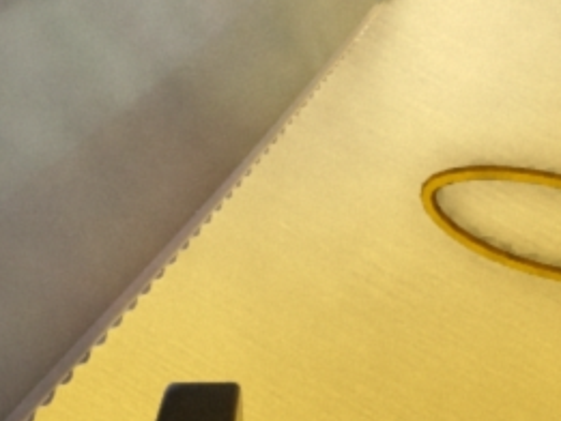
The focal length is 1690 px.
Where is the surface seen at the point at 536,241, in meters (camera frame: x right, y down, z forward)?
(0.063, 0.008, 0.418)

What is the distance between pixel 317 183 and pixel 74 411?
10.2cm

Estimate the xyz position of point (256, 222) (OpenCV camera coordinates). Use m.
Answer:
(-0.006, 0.003, 0.437)

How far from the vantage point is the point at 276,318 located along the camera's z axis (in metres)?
0.445

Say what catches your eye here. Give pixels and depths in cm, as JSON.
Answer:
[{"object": "golden-brown ring", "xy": [454, 228], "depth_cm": 41.8}]

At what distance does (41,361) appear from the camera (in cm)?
19.0

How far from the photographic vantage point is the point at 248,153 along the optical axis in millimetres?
276

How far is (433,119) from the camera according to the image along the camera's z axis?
16.32 inches

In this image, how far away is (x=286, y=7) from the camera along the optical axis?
326 millimetres

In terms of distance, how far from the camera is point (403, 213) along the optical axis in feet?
1.395

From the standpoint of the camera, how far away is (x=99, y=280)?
8.30 inches

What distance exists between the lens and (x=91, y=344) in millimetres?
205
